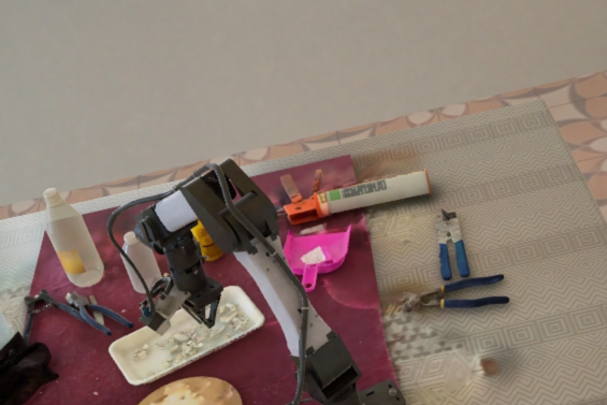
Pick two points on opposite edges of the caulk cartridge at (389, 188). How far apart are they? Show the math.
True size ~ 20.9 cm
Endpoints: (327, 202), (427, 181)
Size in pixels = sqrt((427 - 327)**2 + (202 - 181)**2) = 102 px
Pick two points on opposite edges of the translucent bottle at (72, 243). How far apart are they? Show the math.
True size ~ 7.2 cm
Endpoints: (56, 251), (90, 236)
Size in pixels = sqrt((90 - 56)**2 + (251 - 236)**2) = 37 px
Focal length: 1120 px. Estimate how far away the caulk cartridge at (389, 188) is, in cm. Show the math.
Depth = focal length * true size / size in pixels = 1120 * 20.9 / 102 = 229.5 cm
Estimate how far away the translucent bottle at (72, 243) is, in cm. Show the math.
Depth = focal length * true size / size in pixels = 1120 * 7.2 / 37 = 217.9 cm
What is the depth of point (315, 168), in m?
2.484
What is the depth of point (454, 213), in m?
2.256
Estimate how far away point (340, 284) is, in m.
2.154
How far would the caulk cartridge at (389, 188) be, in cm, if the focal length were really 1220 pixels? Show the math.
Depth = focal length * true size / size in pixels = 1220 * 20.9 / 102 = 250.0 cm
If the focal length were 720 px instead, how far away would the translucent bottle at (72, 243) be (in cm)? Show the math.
Depth = focal length * true size / size in pixels = 720 * 7.2 / 37 = 140.1 cm
